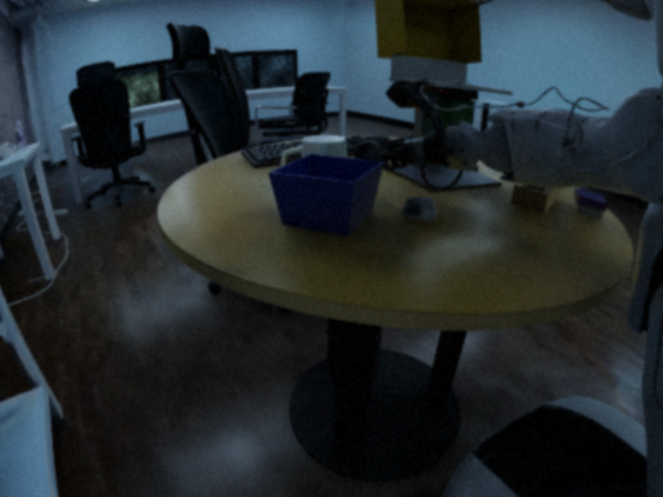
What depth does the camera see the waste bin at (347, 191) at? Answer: 19.9 inches.
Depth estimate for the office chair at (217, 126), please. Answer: 63.4 inches.
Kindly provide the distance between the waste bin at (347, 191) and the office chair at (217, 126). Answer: 51.4 inches.
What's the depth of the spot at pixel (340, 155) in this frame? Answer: 27.6 inches.
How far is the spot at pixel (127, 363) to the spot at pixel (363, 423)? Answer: 38.4 inches.
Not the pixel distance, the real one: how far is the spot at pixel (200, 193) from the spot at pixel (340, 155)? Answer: 11.1 inches.
